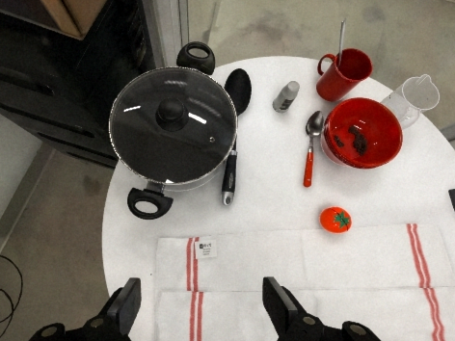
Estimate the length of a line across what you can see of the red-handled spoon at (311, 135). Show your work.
Real span ≈ 18.8 cm
Opposite edges: (302, 184), (317, 110)
Apparent span = √((317 − 302)² + (184 − 110)²) = 76 px
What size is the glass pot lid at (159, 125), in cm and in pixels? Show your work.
Real span ≈ 24.4 cm
Opposite edges: (108, 125), (237, 125)
Apparent span = 237 − 108 = 129 px
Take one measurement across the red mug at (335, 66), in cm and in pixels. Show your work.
Real span ≈ 10.7 cm
Opposite edges: (325, 54), (353, 88)
Apparent span = √((353 − 325)² + (88 − 54)²) = 44 px
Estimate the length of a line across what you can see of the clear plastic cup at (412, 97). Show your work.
Real span ≈ 7.5 cm
Opposite edges: (401, 84), (423, 111)
Apparent span = √((423 − 401)² + (111 − 84)²) = 35 px
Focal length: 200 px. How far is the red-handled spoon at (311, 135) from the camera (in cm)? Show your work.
Distance = focal length × real span ÷ apparent span = 200 × 18.8 ÷ 76 = 49.5 cm
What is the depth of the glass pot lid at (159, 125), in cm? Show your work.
Distance = focal length × real span ÷ apparent span = 200 × 24.4 ÷ 129 = 37.8 cm
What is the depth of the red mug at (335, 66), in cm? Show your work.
Distance = focal length × real span ÷ apparent span = 200 × 10.7 ÷ 44 = 48.6 cm
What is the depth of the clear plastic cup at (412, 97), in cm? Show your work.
Distance = focal length × real span ÷ apparent span = 200 × 7.5 ÷ 35 = 42.9 cm
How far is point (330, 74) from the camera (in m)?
0.475
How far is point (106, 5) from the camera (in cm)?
42.4
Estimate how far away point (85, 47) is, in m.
0.405
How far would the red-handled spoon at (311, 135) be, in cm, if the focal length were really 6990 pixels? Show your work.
Distance = focal length × real span ÷ apparent span = 6990 × 18.8 ÷ 76 = 1729.1 cm
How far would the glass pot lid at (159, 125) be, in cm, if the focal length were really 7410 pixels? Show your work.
Distance = focal length × real span ÷ apparent span = 7410 × 24.4 ÷ 129 = 1401.6 cm
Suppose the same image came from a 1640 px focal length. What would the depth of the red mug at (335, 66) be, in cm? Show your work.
Distance = focal length × real span ÷ apparent span = 1640 × 10.7 ÷ 44 = 398.8 cm
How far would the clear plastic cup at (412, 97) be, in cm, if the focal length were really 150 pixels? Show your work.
Distance = focal length × real span ÷ apparent span = 150 × 7.5 ÷ 35 = 32.1 cm
